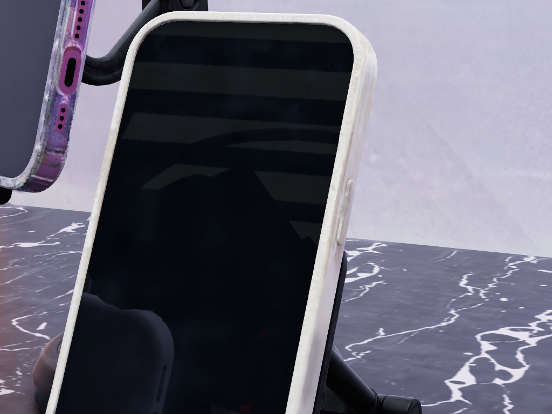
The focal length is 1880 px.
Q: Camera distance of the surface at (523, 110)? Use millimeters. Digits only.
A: 910
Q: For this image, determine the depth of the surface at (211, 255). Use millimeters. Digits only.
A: 510
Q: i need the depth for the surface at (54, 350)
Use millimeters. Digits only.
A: 688
